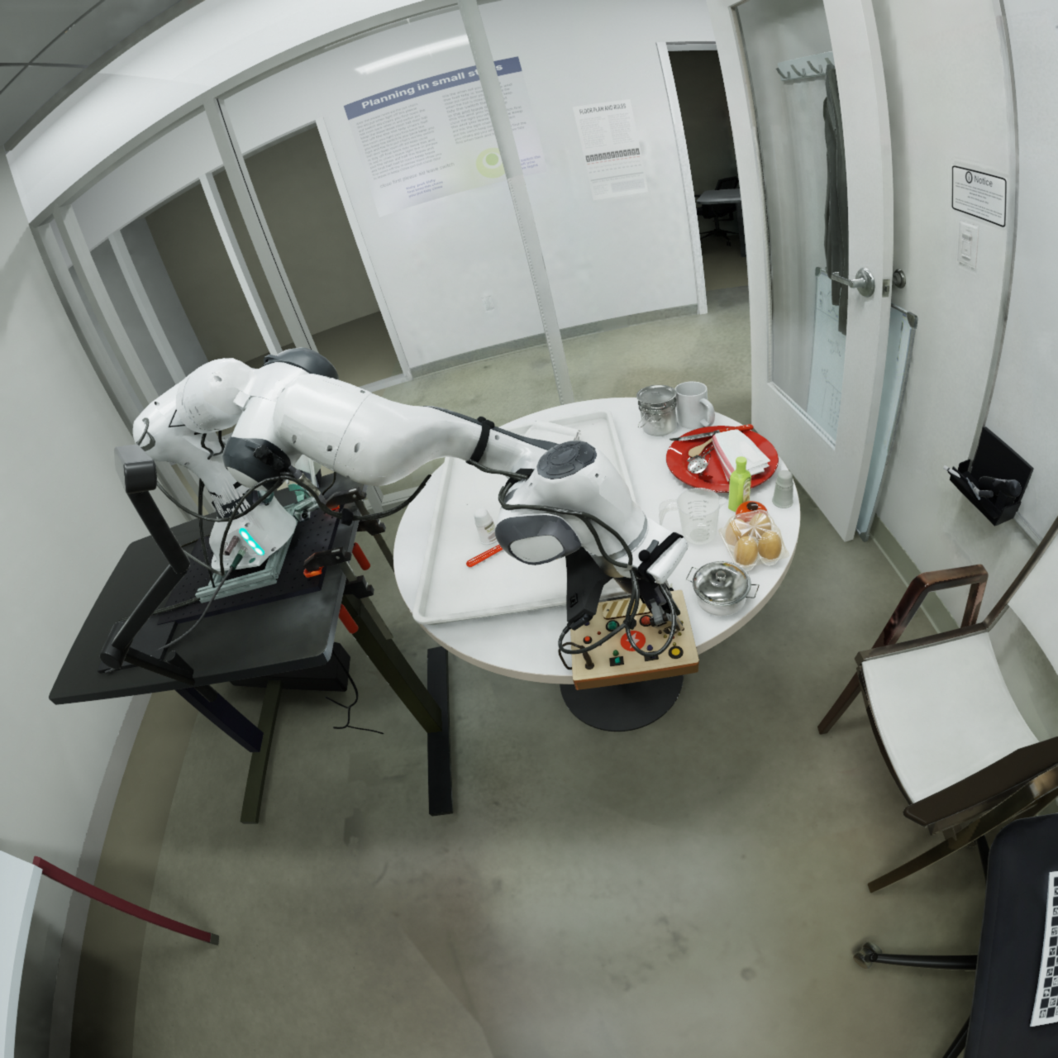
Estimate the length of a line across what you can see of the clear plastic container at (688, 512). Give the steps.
Real size ≈ 11.3 cm
Edges: (660, 503), (718, 522)
Apparent size = √((718 − 660)² + (522 − 503)²) = 61 px
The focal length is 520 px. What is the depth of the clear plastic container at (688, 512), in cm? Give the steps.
Depth = focal length × real size ÷ apparent size = 520 × 11.3 ÷ 61 = 96.3 cm
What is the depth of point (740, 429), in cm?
114.7
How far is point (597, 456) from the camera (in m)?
0.580
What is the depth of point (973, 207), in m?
0.761
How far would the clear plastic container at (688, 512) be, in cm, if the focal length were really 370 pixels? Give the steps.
Depth = focal length × real size ÷ apparent size = 370 × 11.3 ÷ 61 = 68.5 cm
